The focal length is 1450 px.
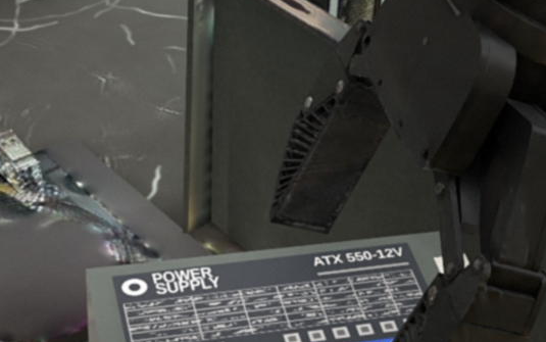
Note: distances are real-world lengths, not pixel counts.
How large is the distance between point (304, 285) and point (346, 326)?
0.03 m

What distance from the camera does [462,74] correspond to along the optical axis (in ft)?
1.45

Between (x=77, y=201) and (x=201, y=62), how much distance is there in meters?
0.13

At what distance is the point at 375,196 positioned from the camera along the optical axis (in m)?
0.67

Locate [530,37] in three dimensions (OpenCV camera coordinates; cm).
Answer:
(7.9, -4.1, 44.2)

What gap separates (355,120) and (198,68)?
19.5 cm

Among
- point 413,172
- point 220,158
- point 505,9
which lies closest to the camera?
point 505,9

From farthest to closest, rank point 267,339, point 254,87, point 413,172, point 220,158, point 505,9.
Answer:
point 220,158, point 254,87, point 413,172, point 267,339, point 505,9

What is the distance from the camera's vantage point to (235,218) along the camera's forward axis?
2.554ft

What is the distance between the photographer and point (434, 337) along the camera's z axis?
0.45 meters

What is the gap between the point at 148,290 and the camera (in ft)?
1.78

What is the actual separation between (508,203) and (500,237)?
10 millimetres

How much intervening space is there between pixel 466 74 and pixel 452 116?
0.045ft

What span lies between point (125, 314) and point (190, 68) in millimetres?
220

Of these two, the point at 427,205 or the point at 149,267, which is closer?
the point at 149,267

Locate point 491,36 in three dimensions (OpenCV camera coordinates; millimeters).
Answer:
(67, -41, 442)

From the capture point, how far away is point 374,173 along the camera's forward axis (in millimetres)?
664

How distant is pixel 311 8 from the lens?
65.4cm

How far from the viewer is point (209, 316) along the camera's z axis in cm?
53.4

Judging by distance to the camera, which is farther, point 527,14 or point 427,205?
point 427,205

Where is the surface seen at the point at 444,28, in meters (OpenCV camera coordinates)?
(0.054, -0.045, 0.458)

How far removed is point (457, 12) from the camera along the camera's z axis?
453 mm

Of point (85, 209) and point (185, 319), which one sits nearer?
point (185, 319)
